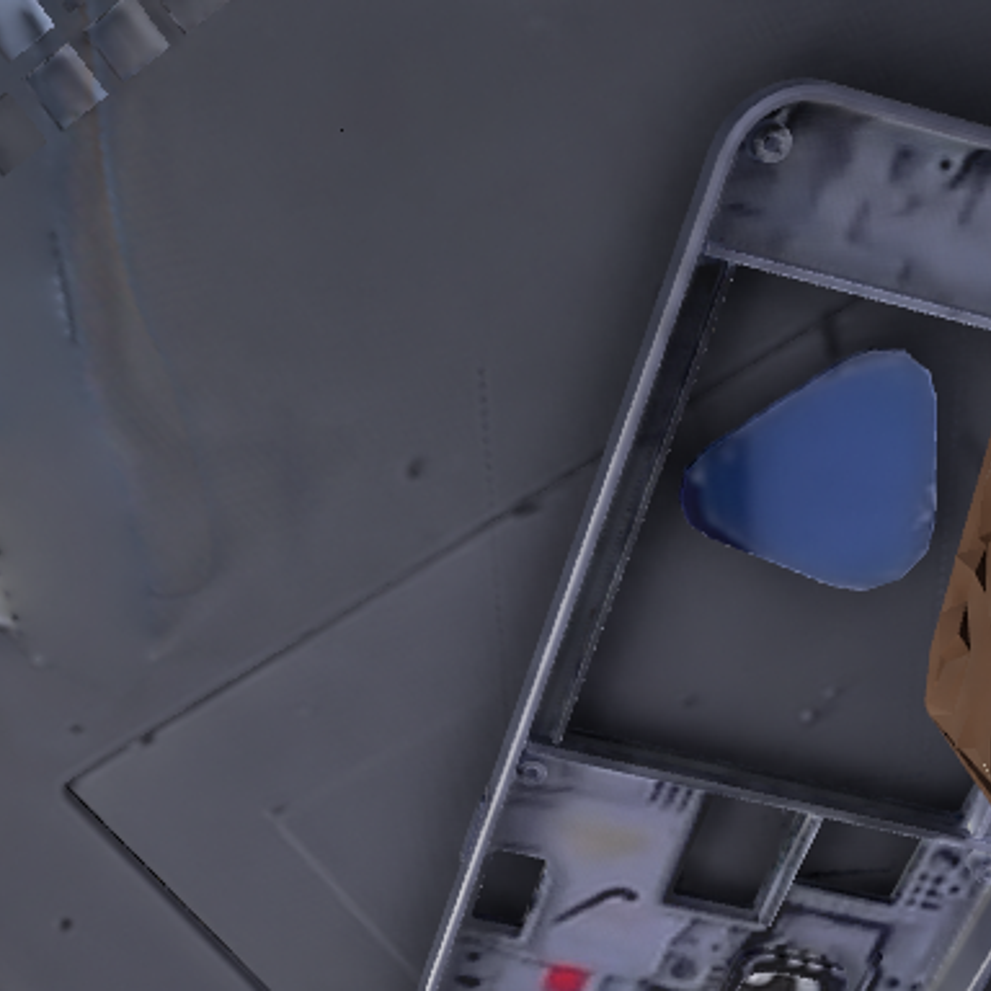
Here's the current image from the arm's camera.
- In 3D, how far are the fingertips from the blue triangular pick at (765, 496)? Roughly is fine.
- 3 in
- In 3D, how far are the fingertips from the spot at pixel (907, 545)? Roughly is fine.
- 3 in
- In 3D, how far are the fingertips from the spot at pixel (383, 486)? Roughly is fine.
- 2 in
